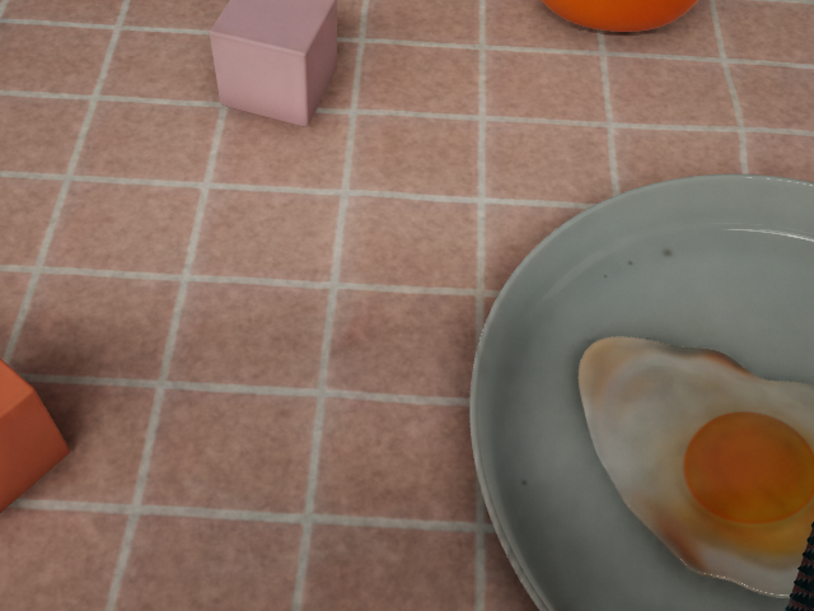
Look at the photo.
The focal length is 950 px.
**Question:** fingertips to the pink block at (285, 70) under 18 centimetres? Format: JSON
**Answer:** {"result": false}

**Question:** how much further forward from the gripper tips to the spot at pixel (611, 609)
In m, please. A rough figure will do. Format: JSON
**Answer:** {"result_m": 0.08}

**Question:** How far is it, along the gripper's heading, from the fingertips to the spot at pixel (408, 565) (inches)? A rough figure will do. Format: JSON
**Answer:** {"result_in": 4}

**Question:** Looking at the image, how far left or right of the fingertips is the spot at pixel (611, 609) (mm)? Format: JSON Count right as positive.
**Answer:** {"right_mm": 55}

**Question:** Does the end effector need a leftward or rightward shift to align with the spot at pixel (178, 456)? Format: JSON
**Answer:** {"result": "left"}

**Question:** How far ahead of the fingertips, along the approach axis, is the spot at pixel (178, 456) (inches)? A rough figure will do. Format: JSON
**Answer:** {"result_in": 5}

